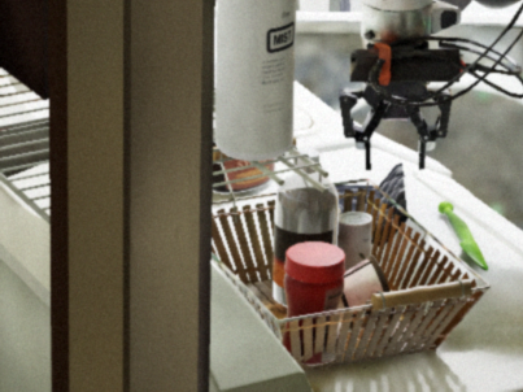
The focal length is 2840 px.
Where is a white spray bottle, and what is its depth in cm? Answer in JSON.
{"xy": [252, 29], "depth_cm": 284.0}
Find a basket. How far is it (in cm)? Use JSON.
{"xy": [397, 344], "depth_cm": 317.0}
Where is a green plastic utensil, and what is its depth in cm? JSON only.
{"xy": [473, 249], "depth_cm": 344.1}
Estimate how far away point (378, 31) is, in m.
3.438
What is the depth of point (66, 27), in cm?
227.9
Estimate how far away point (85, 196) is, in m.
2.345
